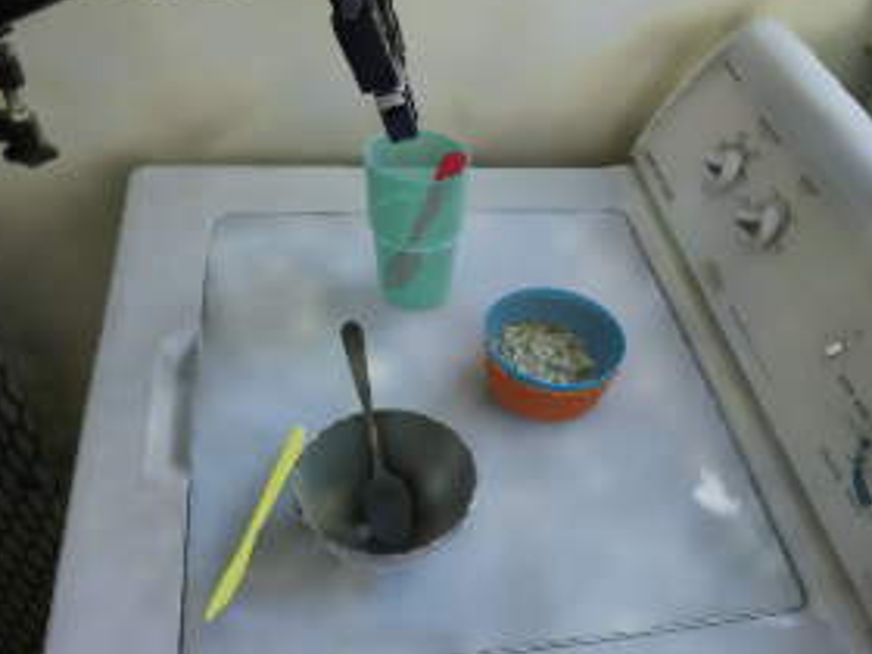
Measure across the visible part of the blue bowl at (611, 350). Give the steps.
Physical size ≈ 11.7 cm
Edge pixels: (486, 339), (625, 339)
Size in pixels = 625 - 486 = 139 px
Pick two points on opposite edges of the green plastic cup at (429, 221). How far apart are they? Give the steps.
Physical size ≈ 7.9 cm
Edge pixels: (368, 221), (463, 221)
Size in pixels = 463 - 368 = 95 px
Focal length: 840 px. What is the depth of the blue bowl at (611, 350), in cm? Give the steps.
Distance from the camera = focal length * physical size / size in pixels = 840 * 11.7 / 139 = 70.7 cm
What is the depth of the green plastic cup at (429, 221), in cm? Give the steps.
Distance from the camera = focal length * physical size / size in pixels = 840 * 7.9 / 95 = 69.9 cm
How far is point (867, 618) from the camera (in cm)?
61.2
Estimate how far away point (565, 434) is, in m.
0.691
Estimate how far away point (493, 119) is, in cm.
98.3
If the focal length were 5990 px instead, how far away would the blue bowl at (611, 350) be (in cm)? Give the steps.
Distance from the camera = focal length * physical size / size in pixels = 5990 * 11.7 / 139 = 504.2 cm
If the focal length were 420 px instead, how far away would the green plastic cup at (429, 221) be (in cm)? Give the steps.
Distance from the camera = focal length * physical size / size in pixels = 420 * 7.9 / 95 = 34.9 cm
